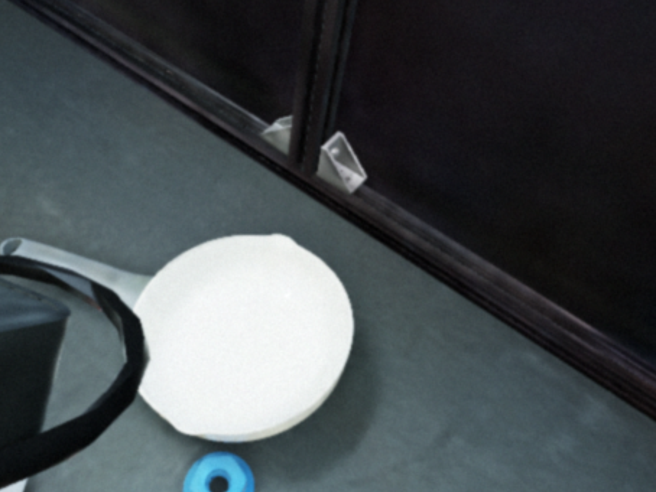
Q1. How far from the blue flanged ring at (197, 479) is pixel (28, 380)?
A1. around 19.6 centimetres

Q2. Not the pixel distance, the real one: how far is pixel (203, 166) from pixel (509, 72)?
A2. around 21.8 centimetres

Q3. Compute the depth of pixel (203, 166) in camera coordinates.
A3. around 40.9 centimetres

Q4. Tell me the distance from the viewpoint to the blue flanged ring at (197, 479).
A4. around 28.3 centimetres

Q5. how far away is pixel (509, 72) from the camera in this shot
A5. around 28.2 centimetres

Q6. Is pixel (139, 365) at a shallower depth than pixel (499, 437)?
A6. yes

Q7. What's the camera's distance to pixel (28, 380)?
A7. around 10.8 centimetres

Q8. For this image, determine the depth of pixel (637, 300).
A8. around 32.7 centimetres

